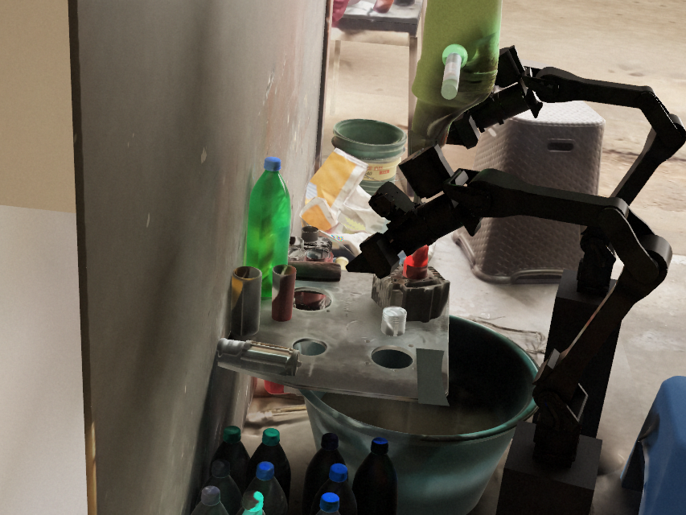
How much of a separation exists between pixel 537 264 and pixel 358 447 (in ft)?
4.156

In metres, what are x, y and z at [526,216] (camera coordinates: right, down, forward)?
(0.515, -0.114, 2.944)

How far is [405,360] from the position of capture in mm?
2268

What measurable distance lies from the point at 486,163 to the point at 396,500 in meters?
1.428

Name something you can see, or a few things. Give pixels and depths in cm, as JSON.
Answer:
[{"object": "brown rod", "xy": [304, 271], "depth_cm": 212.5}, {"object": "dusty red tube", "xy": [281, 306], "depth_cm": 196.5}, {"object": "short silvery cylinder", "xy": [397, 324], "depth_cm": 195.1}]

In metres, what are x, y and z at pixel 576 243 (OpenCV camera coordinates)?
(0.669, -0.040, 3.005)

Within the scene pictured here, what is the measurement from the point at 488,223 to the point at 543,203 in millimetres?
1498

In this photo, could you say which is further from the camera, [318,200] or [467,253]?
[467,253]

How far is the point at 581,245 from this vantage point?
2141 millimetres

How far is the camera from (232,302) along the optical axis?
1907 millimetres

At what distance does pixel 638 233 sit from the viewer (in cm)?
152.0

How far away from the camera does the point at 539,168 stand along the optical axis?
9.506ft

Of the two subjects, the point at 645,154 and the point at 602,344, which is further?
the point at 645,154

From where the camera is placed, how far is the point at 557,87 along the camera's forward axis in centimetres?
200.5

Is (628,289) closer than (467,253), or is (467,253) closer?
(628,289)

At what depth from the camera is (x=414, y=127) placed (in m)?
1.773

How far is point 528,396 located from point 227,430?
23.51 inches

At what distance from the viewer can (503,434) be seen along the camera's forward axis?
1.917m
